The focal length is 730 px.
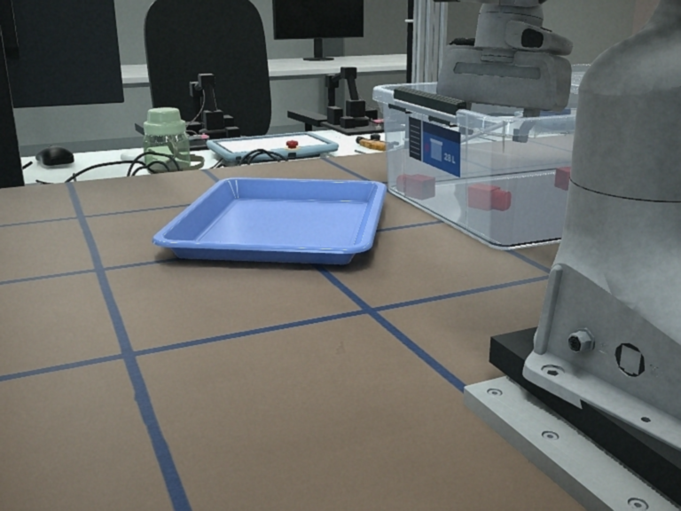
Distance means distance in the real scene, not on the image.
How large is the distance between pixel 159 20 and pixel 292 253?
201.6cm

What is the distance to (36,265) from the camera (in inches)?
34.57

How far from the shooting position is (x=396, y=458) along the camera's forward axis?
508 mm

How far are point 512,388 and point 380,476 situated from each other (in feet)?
0.462

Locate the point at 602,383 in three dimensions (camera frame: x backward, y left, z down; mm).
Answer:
(-512, -185, 90)

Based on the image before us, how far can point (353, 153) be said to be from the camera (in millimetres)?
1894

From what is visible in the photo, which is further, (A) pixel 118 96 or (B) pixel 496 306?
(A) pixel 118 96

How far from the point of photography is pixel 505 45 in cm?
98.2

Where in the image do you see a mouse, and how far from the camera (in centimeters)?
(61,153), 175.0 centimeters

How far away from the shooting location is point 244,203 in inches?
44.42

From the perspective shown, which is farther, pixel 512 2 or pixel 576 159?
pixel 512 2

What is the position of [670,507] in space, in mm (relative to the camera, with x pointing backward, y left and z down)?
(-434, -197, 151)

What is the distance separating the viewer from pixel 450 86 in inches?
42.24

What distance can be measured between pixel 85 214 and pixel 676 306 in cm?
86.6

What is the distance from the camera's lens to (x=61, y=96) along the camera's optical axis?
135.1 cm

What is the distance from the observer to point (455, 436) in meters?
0.532

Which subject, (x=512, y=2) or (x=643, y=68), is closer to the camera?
(x=643, y=68)

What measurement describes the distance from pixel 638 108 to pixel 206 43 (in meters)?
2.426

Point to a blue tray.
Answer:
[303,220]
